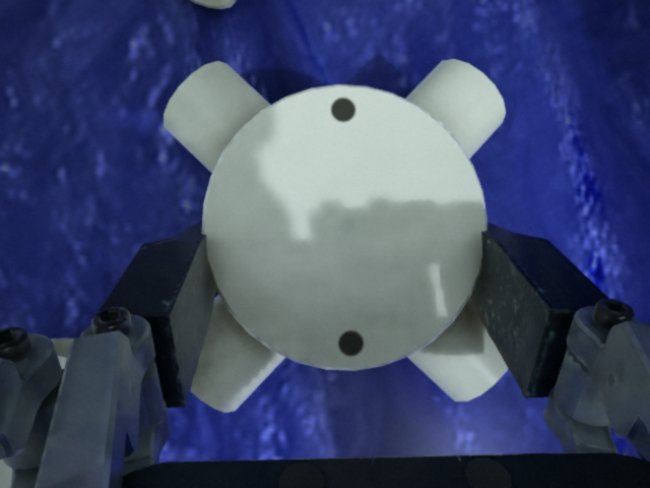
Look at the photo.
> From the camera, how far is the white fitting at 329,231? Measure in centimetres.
Maybe 11 centimetres.
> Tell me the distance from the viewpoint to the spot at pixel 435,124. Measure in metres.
Depth: 0.11 metres.
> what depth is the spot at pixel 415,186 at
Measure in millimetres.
107 millimetres, roughly.
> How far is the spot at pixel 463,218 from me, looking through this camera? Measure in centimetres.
I'd say 11 centimetres.
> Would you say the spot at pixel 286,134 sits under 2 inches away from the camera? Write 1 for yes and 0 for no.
0
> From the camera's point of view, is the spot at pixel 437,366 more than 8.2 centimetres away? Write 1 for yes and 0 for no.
1
